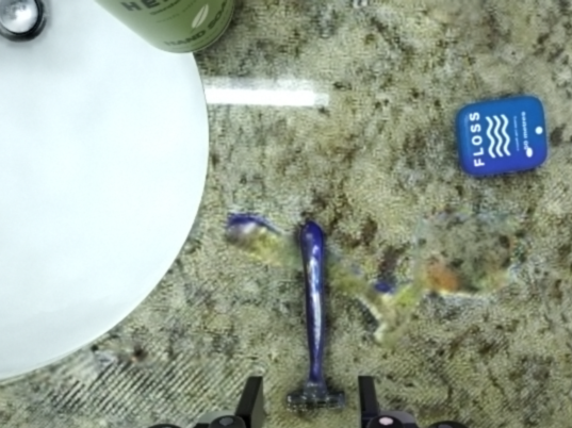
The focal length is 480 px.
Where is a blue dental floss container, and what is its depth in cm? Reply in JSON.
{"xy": [508, 124], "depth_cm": 28.7}
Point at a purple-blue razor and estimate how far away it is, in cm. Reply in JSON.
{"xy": [303, 401], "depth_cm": 31.2}
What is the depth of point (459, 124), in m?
0.29
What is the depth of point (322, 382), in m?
0.31
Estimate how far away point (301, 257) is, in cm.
30.1
